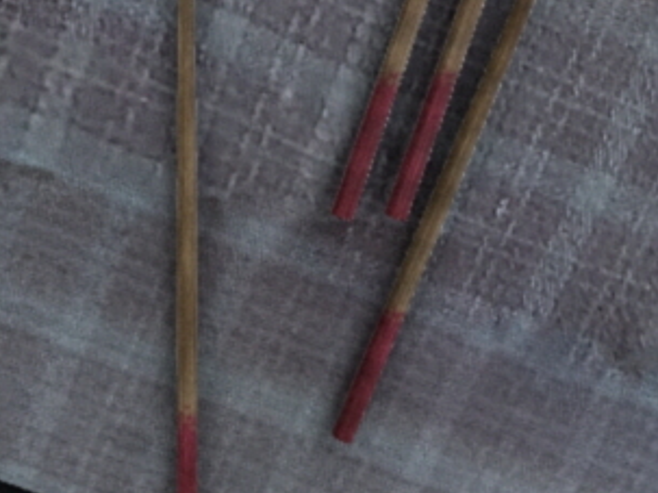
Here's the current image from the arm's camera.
distance from the red end wooden chopstick near (x=185, y=133) to the spot at (x=398, y=35) (centimetres)? Answer in JSON.
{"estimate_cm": 6.7}

Along the viewing direction, how far away is the red end wooden chopstick near (x=185, y=133) (centimetres)? Answer in JSON.
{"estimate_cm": 22.7}

From this vantage point, how far off is the spot at (x=389, y=92) (centimetres)? Answer in JSON.
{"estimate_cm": 23.3}

how far away is the spot at (x=185, y=181) from the camera in this shot
In centimetres, please. Answer in JSON.
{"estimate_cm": 23.1}

Let me know the depth of the spot at (x=383, y=114). In centimetres, please. Answer in JSON.
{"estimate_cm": 23.4}

Distance, the spot at (x=433, y=213) to the spot at (x=190, y=174) (centimetres)? Answer in JSON.
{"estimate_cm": 7.3}

What depth would a depth sensor at the camera report for the spot at (x=433, y=213) (centimetres)? Answer in JSON.
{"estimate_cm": 24.6}

how far the spot at (x=185, y=365) from the spot at (x=389, y=92)
In centimetres, please. Answer in JSON.
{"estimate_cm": 10.3}

